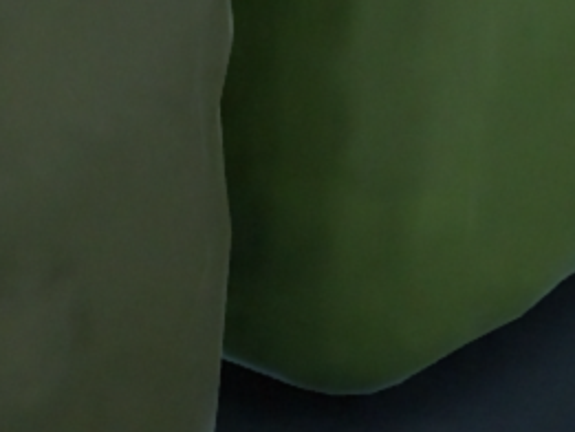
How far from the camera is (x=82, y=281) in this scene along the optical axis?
1.890 feet

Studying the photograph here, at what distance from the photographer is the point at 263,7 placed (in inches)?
25.01

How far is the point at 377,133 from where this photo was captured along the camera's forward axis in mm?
637

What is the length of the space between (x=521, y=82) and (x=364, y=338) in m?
0.045

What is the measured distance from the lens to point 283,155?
2.099 feet

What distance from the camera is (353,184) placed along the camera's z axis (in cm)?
63.9

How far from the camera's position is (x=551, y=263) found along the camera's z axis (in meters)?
0.677

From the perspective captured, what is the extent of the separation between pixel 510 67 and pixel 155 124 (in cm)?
9.2

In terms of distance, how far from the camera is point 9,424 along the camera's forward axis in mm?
566

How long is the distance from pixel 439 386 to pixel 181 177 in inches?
4.18

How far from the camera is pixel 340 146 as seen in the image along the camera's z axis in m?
0.637

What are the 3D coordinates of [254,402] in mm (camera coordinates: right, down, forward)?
(-5, 29, 673)

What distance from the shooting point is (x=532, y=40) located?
0.656m

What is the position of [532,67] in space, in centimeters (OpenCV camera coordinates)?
(3.7, -2.3, 65.9)

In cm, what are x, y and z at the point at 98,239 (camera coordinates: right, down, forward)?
(-2.5, 0.3, 57.5)
